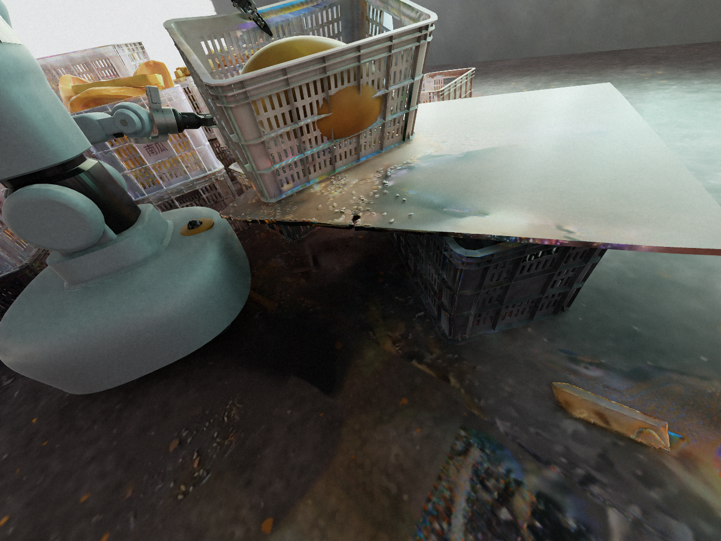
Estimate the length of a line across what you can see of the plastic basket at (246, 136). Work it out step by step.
Real size: about 55.0 cm
Edge pixels: (211, 115), (436, 14)
Size in the image = sqrt((436 - 211)^2 + (115 - 14)^2) = 247 px
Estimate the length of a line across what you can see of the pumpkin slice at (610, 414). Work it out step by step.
Real size: about 4.9 cm
Edge pixels: (605, 428), (615, 402)
Size in the image = sqrt((615 - 605)^2 + (428 - 402)^2) = 28 px
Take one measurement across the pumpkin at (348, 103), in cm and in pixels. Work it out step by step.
Real size: about 11.2 cm
Edge pixels: (344, 87), (357, 133)
Size in the image = sqrt((357 - 344)^2 + (133 - 87)^2) = 48 px
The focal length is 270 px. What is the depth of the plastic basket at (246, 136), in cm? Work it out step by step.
Depth = focal length * real size / size in the image = 270 * 55.0 / 247 = 60.1 cm
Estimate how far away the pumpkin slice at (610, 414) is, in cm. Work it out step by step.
Depth = focal length * real size / size in the image = 270 * 4.9 / 28 = 47.2 cm
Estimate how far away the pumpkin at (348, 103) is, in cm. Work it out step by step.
Depth = focal length * real size / size in the image = 270 * 11.2 / 48 = 63.0 cm
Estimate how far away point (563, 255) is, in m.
0.513
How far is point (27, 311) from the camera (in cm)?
61.7
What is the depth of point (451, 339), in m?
0.644
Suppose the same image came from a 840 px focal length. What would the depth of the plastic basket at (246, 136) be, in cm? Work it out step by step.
Depth = focal length * real size / size in the image = 840 * 55.0 / 247 = 187.0 cm
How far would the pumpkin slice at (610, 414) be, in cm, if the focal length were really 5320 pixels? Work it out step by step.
Depth = focal length * real size / size in the image = 5320 * 4.9 / 28 = 931.0 cm
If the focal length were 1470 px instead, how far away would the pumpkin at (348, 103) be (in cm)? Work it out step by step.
Depth = focal length * real size / size in the image = 1470 * 11.2 / 48 = 343.0 cm
